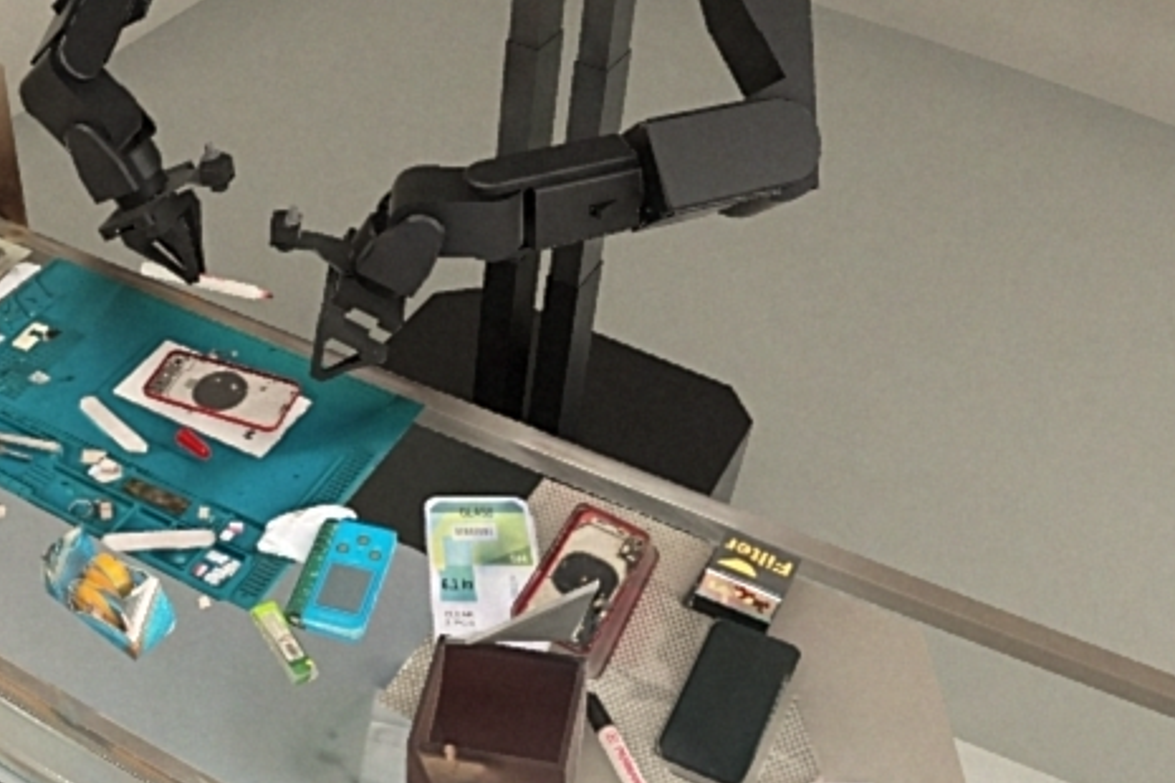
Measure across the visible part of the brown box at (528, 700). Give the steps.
Actual size ~ 11.9 cm
Endpoints: (425, 686), (585, 709)
Apparent size = sqrt((585 - 425)**2 + (709 - 686)**2) = 162 px
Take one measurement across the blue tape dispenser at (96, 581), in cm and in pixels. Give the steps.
Actual size ~ 12.0 cm
Endpoints: (50, 545), (166, 635)
Apparent size = sqrt((166 - 50)**2 + (635 - 545)**2) = 147 px
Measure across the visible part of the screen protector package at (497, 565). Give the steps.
Actual size ~ 9.3 cm
Endpoints: (430, 571), (537, 562)
Apparent size = sqrt((537 - 430)**2 + (571 - 562)**2) = 107 px
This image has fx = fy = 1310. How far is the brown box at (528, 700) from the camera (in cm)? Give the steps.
Distance from the camera = focal length * actual size / apparent size = 1310 * 11.9 / 162 = 96.2 cm
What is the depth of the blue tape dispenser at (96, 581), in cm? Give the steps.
Distance from the camera = focal length * actual size / apparent size = 1310 * 12.0 / 147 = 106.9 cm
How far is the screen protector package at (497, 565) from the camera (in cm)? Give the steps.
Distance from the camera = focal length * actual size / apparent size = 1310 * 9.3 / 107 = 113.9 cm
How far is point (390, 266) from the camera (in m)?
1.101
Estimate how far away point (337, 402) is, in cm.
126.5
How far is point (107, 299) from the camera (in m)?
1.375
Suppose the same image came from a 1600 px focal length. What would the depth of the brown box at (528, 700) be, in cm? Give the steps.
Distance from the camera = focal length * actual size / apparent size = 1600 * 11.9 / 162 = 117.5 cm
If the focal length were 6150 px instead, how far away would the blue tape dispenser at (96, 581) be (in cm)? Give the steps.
Distance from the camera = focal length * actual size / apparent size = 6150 * 12.0 / 147 = 502.0 cm
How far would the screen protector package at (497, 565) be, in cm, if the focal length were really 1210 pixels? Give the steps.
Distance from the camera = focal length * actual size / apparent size = 1210 * 9.3 / 107 = 105.2 cm
